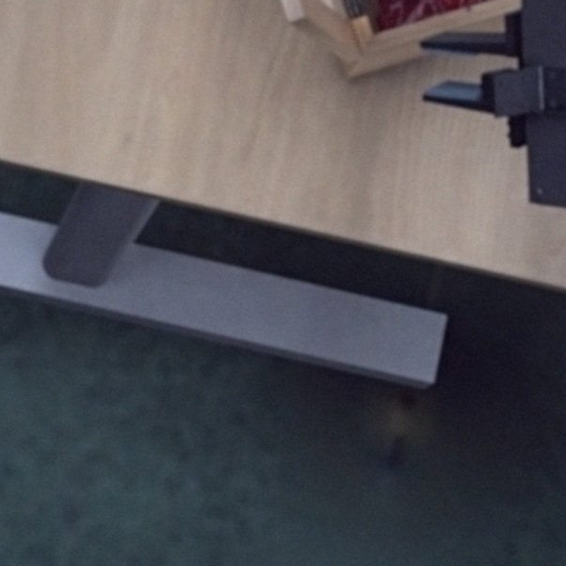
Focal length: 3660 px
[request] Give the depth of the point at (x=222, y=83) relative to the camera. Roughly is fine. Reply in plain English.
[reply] 8ft, roughly.
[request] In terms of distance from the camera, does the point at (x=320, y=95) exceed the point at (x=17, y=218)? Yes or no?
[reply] No
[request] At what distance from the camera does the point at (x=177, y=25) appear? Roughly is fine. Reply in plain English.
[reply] 8ft or so.
